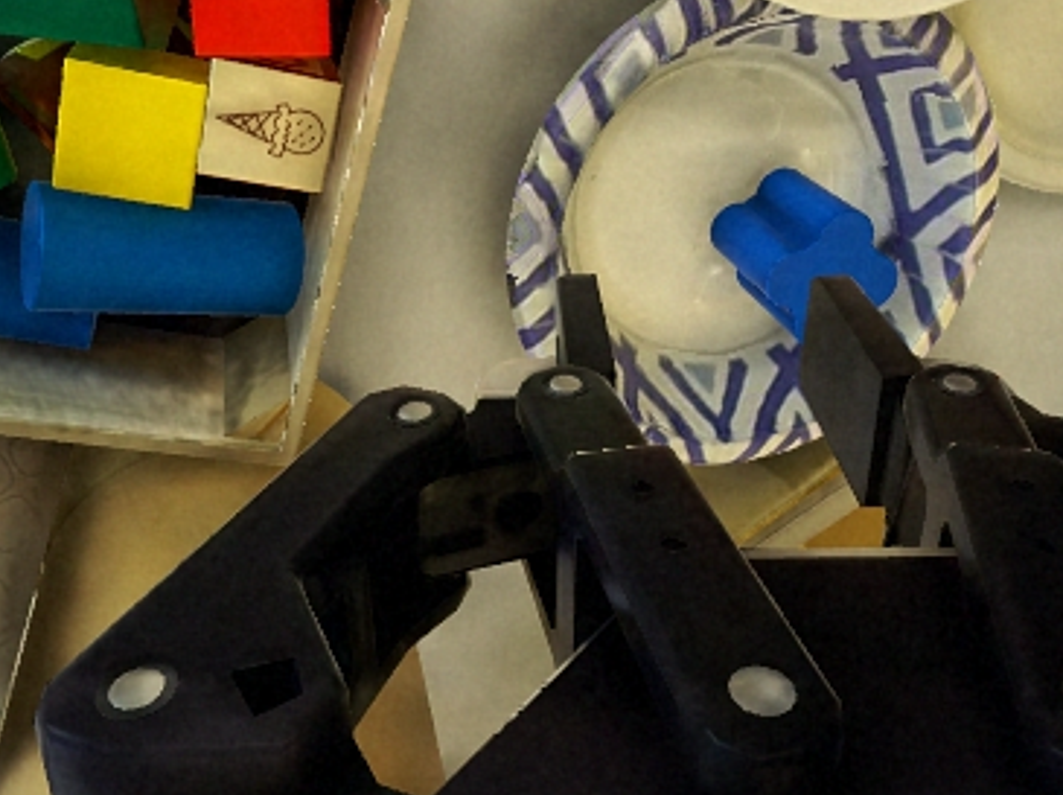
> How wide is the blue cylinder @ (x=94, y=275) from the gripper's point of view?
2.5 cm
